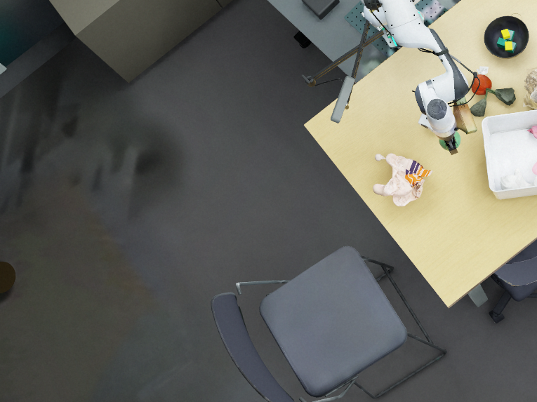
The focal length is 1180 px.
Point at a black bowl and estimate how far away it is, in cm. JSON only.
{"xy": [493, 31], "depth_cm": 455.2}
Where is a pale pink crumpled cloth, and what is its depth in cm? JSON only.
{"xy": [399, 187], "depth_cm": 440.2}
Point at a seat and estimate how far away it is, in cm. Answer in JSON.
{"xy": [358, 330], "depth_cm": 466.1}
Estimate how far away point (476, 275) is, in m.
4.392
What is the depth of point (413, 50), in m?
4.622
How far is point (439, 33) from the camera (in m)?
4.616
